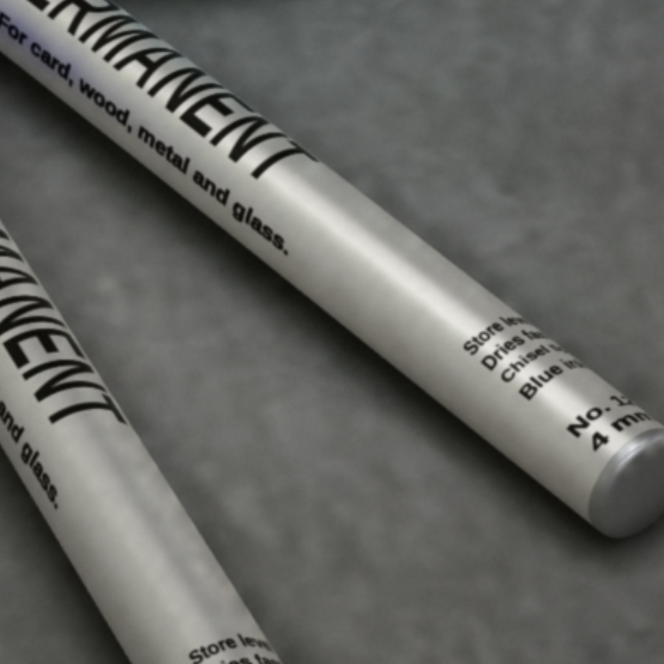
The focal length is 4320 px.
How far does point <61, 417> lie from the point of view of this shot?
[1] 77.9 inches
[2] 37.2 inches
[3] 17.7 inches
3
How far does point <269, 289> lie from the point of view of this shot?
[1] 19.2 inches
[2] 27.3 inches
1
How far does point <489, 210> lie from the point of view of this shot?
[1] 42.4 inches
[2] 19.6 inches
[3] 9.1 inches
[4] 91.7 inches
2
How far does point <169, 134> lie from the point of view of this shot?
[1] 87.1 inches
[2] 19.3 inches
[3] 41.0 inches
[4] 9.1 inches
2
